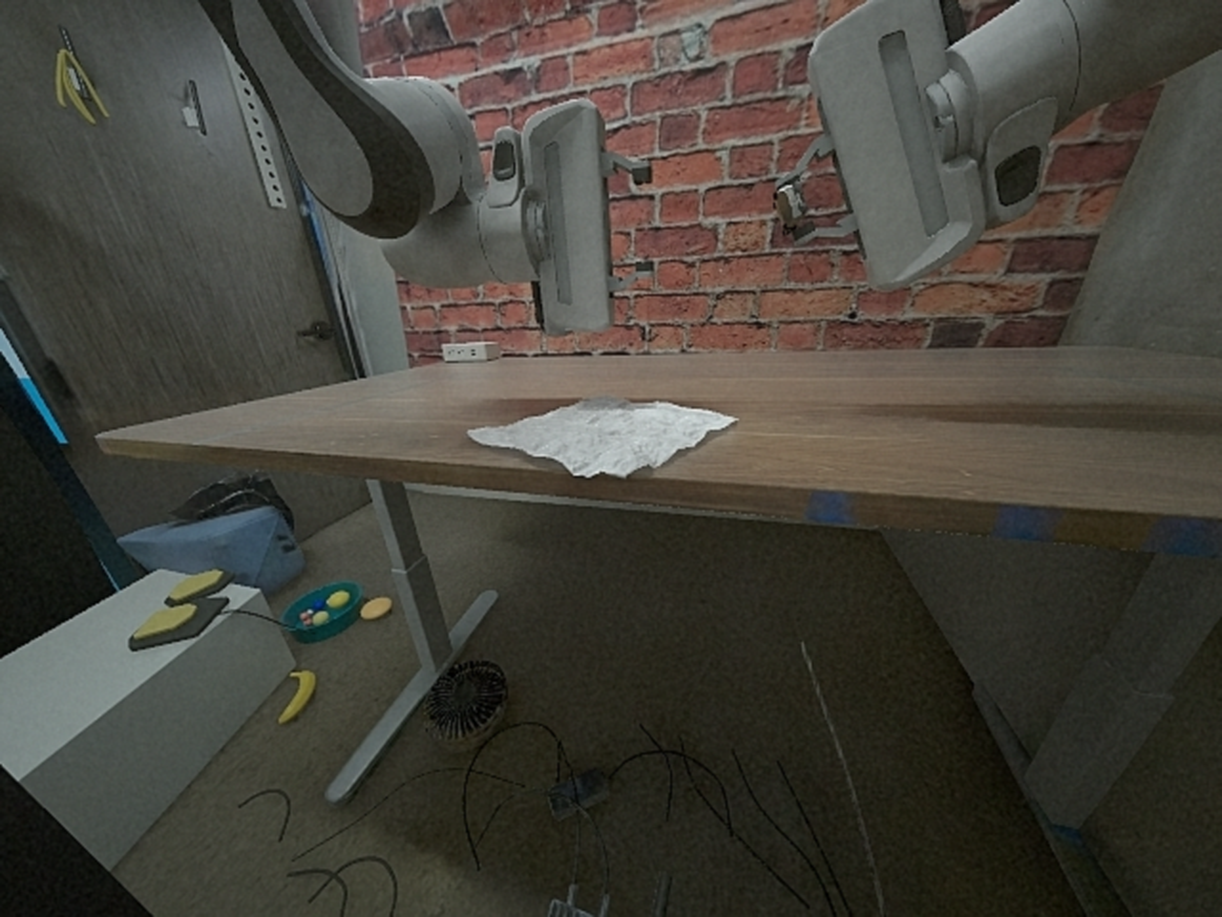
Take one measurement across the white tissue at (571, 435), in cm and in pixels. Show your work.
Actual size ≈ 21.6 cm
Opposite edges: (468, 430), (696, 441)
Apparent size = sqrt((696 - 468)^2 + (441 - 430)^2) = 228 px
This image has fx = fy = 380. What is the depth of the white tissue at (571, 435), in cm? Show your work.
Distance = focal length * actual size / apparent size = 380 * 21.6 / 228 = 36.0 cm
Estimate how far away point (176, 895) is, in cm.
71.7
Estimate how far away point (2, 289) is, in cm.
103.2
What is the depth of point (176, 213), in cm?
134.6
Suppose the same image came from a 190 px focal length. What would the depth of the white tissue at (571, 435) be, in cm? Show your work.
Distance = focal length * actual size / apparent size = 190 * 21.6 / 228 = 18.0 cm
